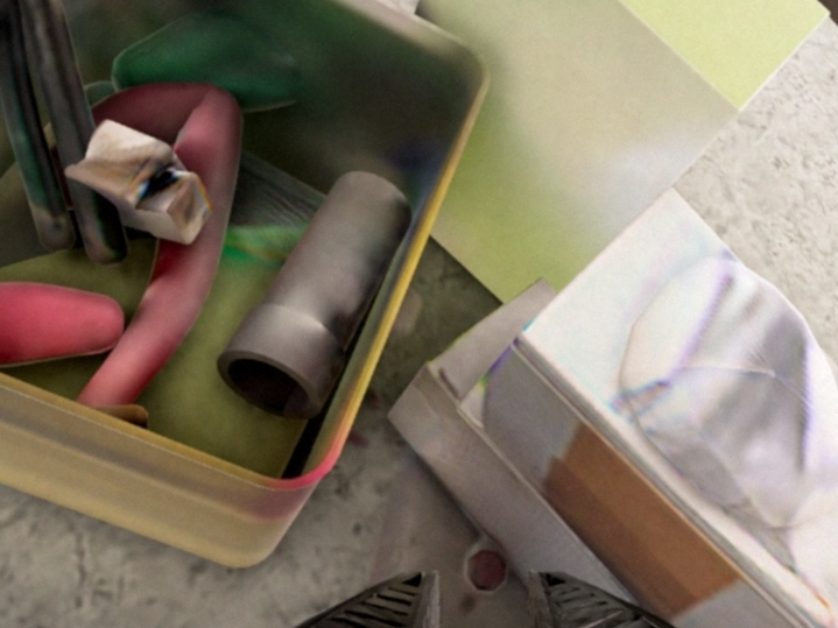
- Ignore everything else; how wide is the grey pipe fitting (centimetres)?
- 2.4 cm wide.
- What's your best estimate of how long the grey pipe fitting is (centimetres)?
- It's 7.2 cm long.
- Find the depth of the white box at (691,475). (Unit: centimetres)
- It's about 17.5 cm away.
- What's the depth to the grey pipe fitting (centimetres)?
- Maybe 19.6 cm.
